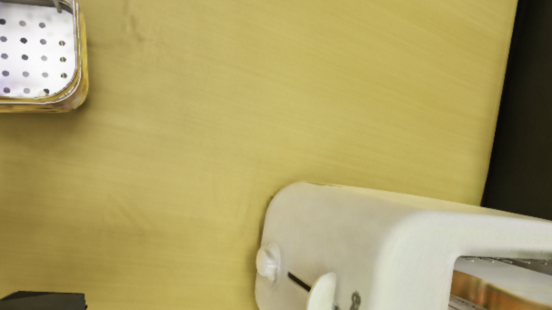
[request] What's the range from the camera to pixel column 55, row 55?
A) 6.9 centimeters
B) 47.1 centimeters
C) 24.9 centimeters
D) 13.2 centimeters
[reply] C
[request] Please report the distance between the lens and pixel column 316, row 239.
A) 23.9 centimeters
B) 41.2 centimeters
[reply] A
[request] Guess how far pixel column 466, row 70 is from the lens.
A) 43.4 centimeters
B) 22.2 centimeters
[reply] A
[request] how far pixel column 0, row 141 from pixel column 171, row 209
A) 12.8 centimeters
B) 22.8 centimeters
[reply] A
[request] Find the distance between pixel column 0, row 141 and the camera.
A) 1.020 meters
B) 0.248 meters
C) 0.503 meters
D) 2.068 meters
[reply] B
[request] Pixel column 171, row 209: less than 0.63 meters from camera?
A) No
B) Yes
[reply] B
